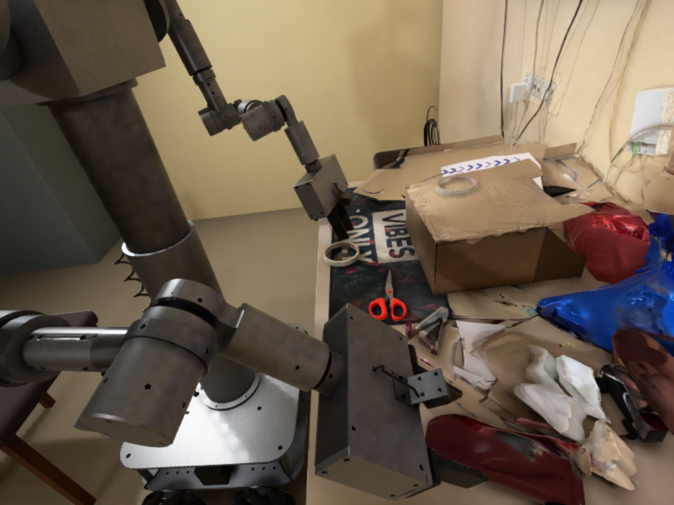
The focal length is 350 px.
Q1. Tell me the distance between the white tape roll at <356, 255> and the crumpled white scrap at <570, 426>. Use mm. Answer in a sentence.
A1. They're about 488 millimeters apart.

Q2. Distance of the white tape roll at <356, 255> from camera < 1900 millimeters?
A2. yes

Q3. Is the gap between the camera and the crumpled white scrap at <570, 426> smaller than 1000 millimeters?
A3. yes

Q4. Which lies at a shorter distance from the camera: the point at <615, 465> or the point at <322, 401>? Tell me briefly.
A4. Looks like the point at <322, 401>.

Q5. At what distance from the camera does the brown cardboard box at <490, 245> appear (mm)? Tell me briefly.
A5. About 618 millimeters from the camera.

